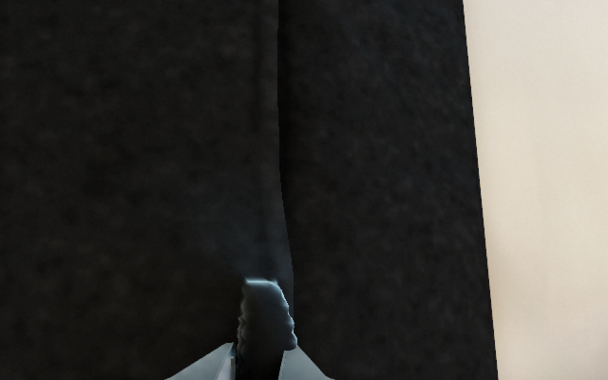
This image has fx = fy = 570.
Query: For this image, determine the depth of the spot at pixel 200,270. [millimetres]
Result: 124 millimetres or so.
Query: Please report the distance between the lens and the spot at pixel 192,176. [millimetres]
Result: 136 millimetres.
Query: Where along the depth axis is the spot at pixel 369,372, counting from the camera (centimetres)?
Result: Estimated at 15 centimetres.
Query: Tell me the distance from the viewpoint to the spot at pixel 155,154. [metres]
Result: The depth is 0.14 metres.
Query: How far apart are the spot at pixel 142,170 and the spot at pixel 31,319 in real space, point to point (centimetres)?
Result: That's roughly 4 centimetres.
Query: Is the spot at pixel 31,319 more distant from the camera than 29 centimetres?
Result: No.
